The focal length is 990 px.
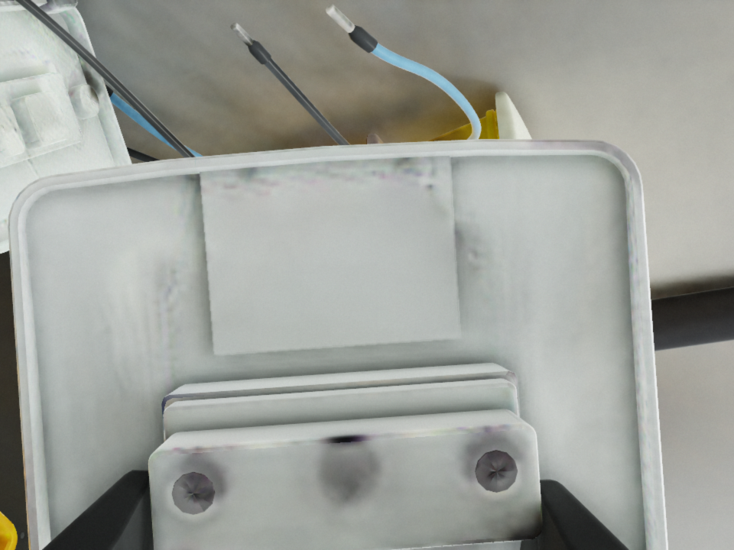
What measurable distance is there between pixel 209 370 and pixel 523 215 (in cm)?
4.7

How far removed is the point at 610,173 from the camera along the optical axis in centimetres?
13.0

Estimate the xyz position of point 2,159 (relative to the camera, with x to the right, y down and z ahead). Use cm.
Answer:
(-9.6, -3.0, 26.0)

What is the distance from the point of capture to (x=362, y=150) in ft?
0.414

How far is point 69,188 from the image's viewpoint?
128 mm

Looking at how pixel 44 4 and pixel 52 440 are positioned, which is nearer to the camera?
pixel 52 440

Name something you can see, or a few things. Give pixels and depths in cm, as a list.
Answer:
- long black rod [719, 325]: 51.4 cm

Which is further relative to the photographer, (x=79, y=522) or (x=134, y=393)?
(x=134, y=393)

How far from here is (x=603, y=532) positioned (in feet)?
0.313

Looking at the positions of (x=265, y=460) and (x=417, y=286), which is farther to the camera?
(x=417, y=286)

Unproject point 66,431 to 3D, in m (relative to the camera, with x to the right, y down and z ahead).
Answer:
(-0.039, 0.020, 0.130)

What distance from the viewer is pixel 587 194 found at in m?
0.131

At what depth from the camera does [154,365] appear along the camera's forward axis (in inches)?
5.18

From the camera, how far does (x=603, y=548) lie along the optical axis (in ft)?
0.302

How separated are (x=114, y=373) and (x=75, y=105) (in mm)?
189

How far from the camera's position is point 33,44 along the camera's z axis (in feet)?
0.948

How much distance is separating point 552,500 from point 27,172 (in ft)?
0.697
